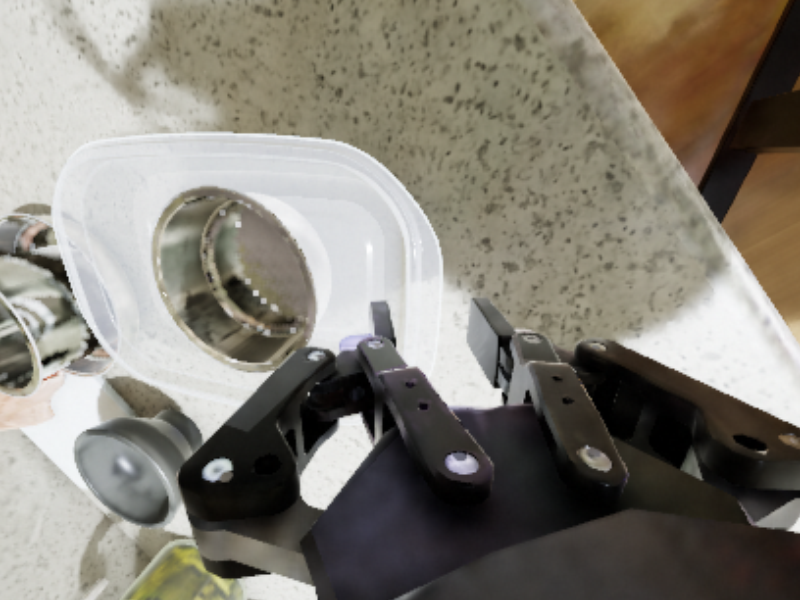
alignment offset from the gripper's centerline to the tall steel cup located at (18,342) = left: 30 cm / down: 8 cm
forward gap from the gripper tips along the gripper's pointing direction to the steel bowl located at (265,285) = 10 cm
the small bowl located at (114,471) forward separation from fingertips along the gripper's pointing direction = 11 cm
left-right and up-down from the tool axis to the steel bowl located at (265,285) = left: 9 cm / down: 2 cm
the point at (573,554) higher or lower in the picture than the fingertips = lower
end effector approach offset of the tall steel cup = 14 cm
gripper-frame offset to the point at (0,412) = left: 34 cm / down: 15 cm / forward: 15 cm
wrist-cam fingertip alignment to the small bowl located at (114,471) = left: 24 cm / down: 19 cm
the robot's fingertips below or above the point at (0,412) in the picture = above
